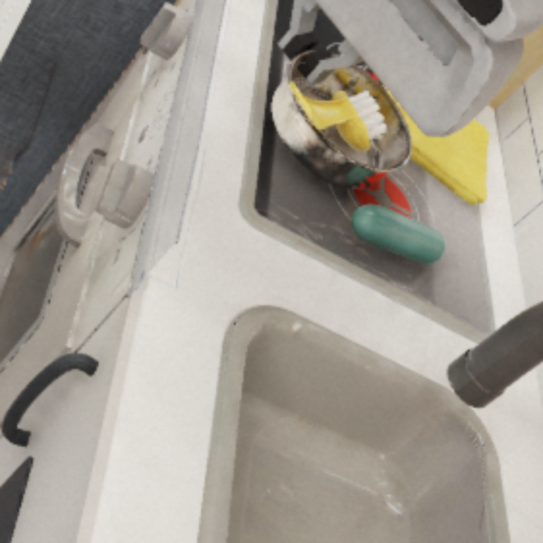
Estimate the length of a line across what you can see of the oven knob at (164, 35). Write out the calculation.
Real size ≈ 3.9 cm
Edge pixels: (152, 52), (183, 9)
Apparent size = sqrt((183 - 152)^2 + (52 - 9)^2) = 53 px
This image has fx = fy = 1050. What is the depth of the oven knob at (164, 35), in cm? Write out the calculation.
Depth = focal length * real size / apparent size = 1050 * 3.9 / 53 = 77.3 cm
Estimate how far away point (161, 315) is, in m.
0.519
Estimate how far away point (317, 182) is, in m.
0.667
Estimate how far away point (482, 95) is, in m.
0.595
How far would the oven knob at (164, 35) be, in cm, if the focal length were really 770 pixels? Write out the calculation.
Depth = focal length * real size / apparent size = 770 * 3.9 / 53 = 56.7 cm
